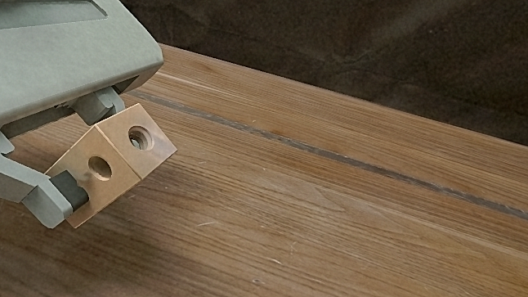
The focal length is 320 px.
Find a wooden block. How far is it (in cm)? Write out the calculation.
Position in the image: (114, 156)
Edges: (82, 135), (127, 191)
Size in pixels = √((127 - 82)² + (191 - 135)²) = 72 px
True size ≈ 3.0 cm
Distance = focal length × true size / size in pixels = 320 × 3.0 / 72 = 13.3 cm
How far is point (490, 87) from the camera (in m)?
0.572
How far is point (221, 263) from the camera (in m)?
0.229
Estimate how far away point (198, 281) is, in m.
0.213
